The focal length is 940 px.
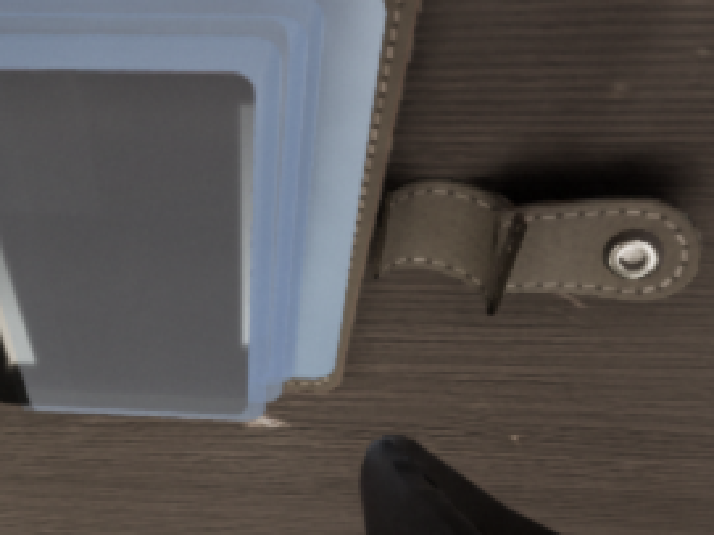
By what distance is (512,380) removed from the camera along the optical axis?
0.218 m

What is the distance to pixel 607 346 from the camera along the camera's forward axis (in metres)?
0.210

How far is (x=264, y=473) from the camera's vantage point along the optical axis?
0.246 metres

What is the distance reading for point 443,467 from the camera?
13.0 cm

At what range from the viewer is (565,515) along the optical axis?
26.5cm

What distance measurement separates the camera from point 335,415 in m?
0.227

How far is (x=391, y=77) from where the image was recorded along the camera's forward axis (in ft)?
0.498

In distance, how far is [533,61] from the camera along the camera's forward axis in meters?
0.156
